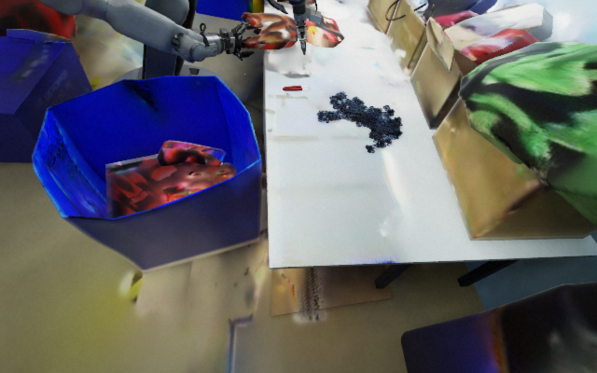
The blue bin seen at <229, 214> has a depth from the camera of 918 millimetres.
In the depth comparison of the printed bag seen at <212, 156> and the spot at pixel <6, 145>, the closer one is the printed bag seen at <212, 156>.
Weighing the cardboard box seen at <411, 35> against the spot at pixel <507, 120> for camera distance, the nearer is the spot at pixel <507, 120>.
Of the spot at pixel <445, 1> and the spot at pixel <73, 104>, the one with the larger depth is the spot at pixel <445, 1>.
